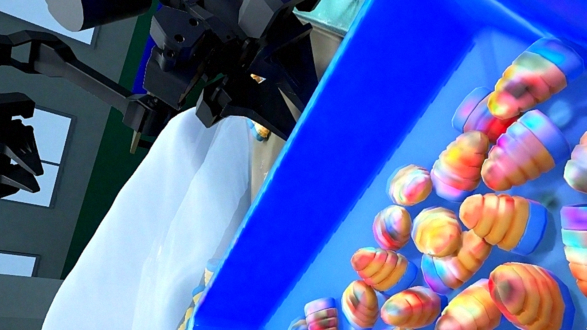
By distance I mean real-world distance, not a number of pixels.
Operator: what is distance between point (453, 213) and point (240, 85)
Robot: 220 mm
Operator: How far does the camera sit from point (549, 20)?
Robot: 142 mm
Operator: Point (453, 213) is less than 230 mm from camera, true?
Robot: Yep
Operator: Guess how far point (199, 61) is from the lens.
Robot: 257 mm
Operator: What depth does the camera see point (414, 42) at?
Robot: 210 mm
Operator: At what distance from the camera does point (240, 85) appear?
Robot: 328 mm
